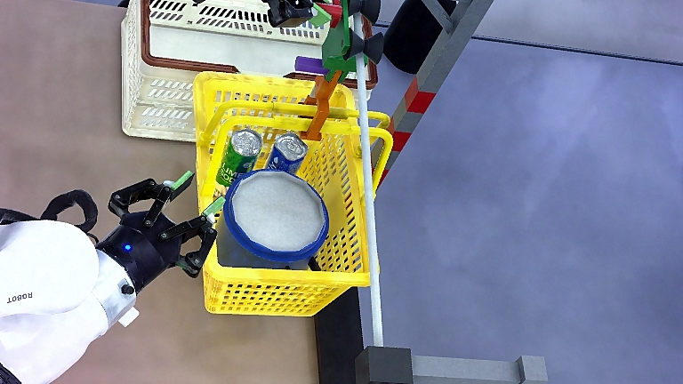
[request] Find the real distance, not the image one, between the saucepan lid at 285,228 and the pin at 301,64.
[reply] Estimated: 1.0 feet.
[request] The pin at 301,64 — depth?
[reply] It's about 5.5 feet away.
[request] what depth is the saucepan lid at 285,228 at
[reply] Roughly 6.3 feet from the viewpoint.
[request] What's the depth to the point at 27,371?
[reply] 4.4 feet or so.
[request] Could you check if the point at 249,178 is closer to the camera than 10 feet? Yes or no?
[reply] yes
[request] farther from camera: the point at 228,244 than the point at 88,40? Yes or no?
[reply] no
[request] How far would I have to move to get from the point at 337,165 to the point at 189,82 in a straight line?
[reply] My estimate is 0.9 feet.
